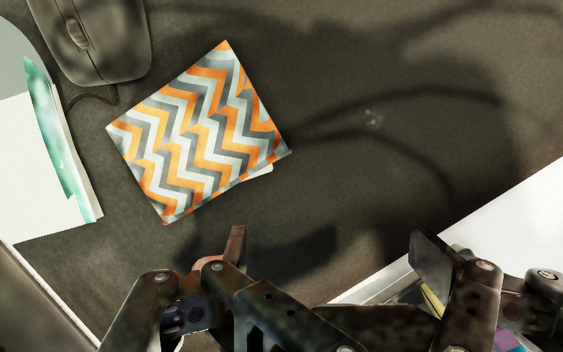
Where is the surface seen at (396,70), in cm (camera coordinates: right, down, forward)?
(7.4, -6.9, 19.1)

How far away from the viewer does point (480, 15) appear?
0.601ft

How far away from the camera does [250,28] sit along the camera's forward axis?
0.623 feet

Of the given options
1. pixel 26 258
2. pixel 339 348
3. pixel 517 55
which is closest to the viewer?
pixel 339 348

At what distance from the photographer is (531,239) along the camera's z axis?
8.31 inches

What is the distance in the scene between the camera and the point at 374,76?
7.57 inches

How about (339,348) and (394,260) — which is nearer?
(339,348)

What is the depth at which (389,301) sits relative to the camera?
204mm

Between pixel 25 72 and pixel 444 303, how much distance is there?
10.45 inches

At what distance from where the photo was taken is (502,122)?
0.194 metres

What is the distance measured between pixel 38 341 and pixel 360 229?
264 millimetres

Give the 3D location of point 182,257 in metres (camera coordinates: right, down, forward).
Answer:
(-0.074, 0.061, 0.221)

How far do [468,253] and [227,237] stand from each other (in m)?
0.167

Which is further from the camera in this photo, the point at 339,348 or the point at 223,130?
the point at 223,130

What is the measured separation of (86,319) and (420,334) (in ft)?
0.842

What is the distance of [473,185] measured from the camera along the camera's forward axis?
0.203m

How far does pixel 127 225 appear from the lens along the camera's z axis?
218 mm
